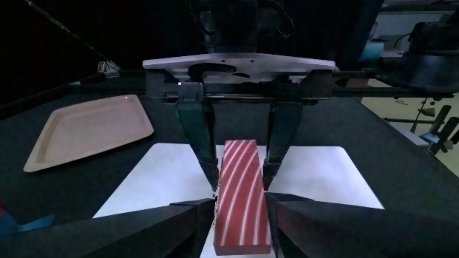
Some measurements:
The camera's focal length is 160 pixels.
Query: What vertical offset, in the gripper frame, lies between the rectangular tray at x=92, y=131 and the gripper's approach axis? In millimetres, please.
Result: up by 18
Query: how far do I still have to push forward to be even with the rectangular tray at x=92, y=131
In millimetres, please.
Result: 195
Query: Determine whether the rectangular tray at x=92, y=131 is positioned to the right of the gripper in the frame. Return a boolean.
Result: False
